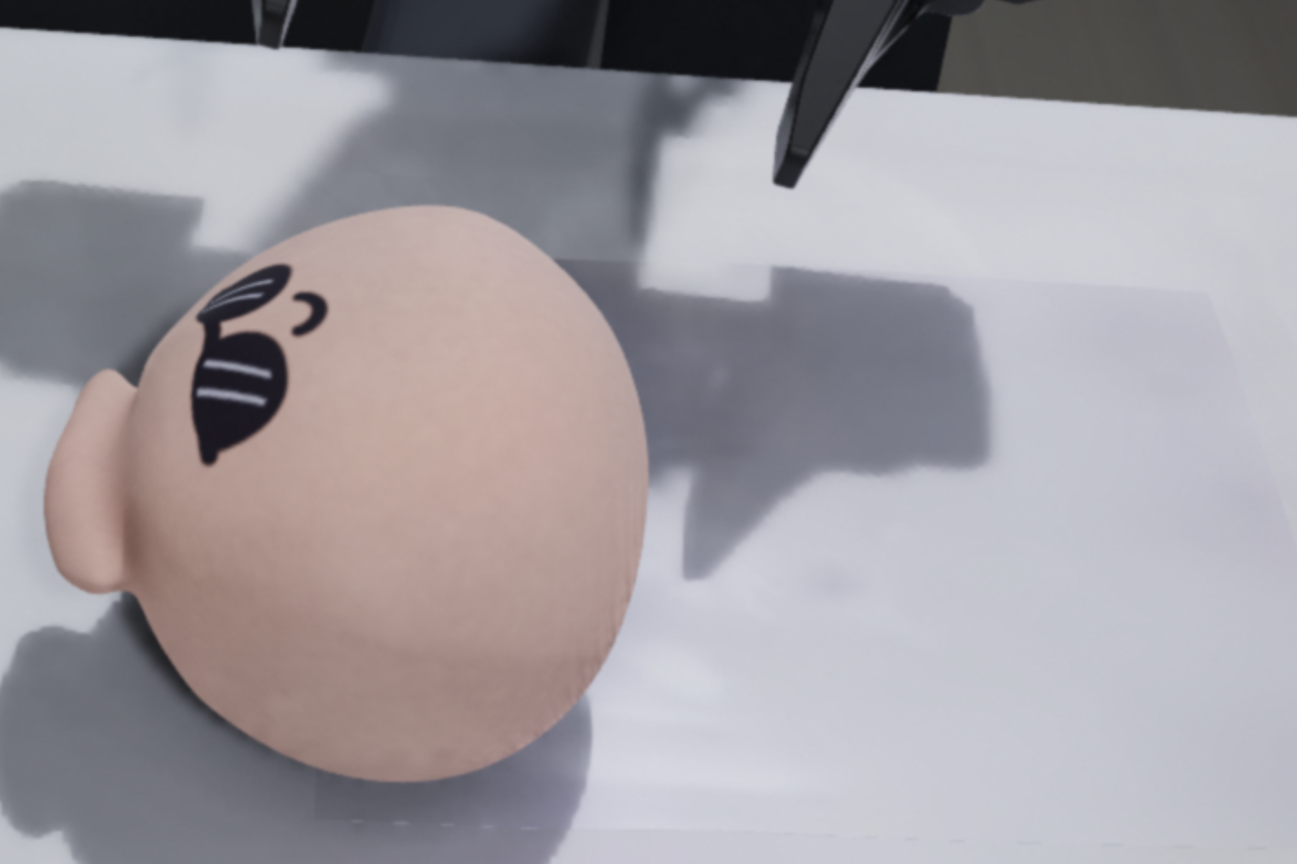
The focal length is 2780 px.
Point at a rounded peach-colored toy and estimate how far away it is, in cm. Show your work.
Position in the image: (422, 492)
Opposite edges: (197, 695), (568, 276)
Size in pixels = sqrt((568 - 197)^2 + (695 - 276)^2) = 560 px
Physical size: about 8.3 cm
Distance = focal length * physical size / size in pixels = 2780 * 8.3 / 560 = 41.2 cm
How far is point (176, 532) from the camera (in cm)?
39.9
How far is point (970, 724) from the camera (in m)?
0.460
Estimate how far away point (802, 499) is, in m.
0.504
